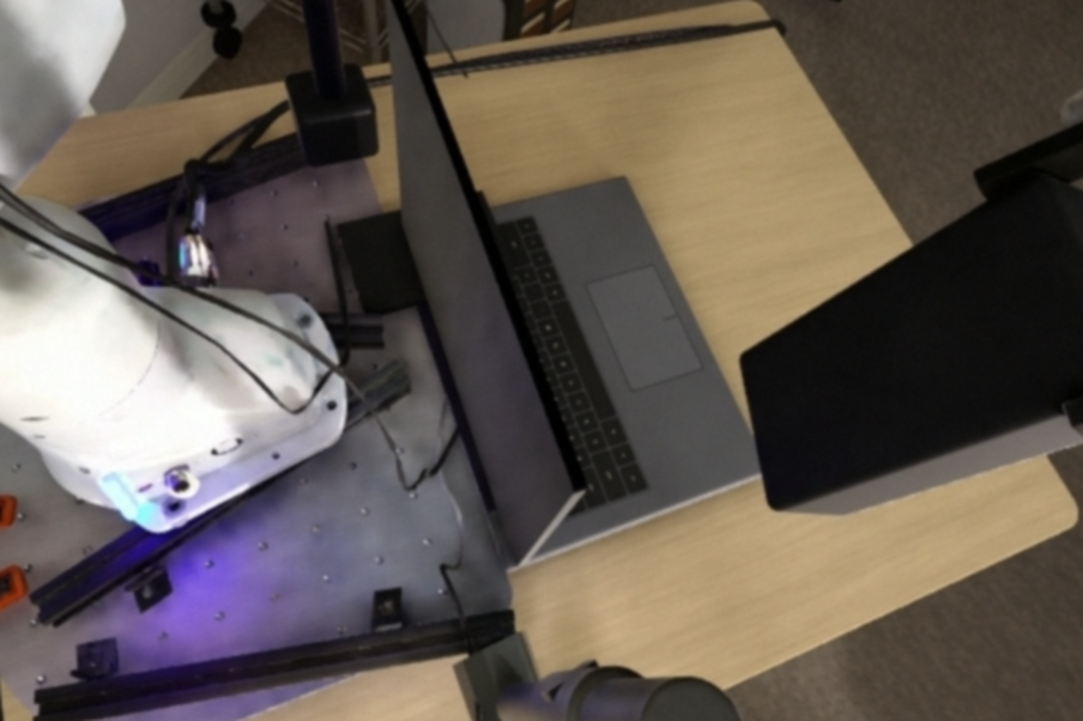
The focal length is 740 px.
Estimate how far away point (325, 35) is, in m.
0.586
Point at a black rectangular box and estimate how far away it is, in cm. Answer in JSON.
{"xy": [944, 371], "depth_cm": 24.8}
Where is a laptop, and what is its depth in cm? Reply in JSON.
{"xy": [611, 335], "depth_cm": 68.7}
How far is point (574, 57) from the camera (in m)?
0.841
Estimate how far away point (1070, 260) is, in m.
0.218
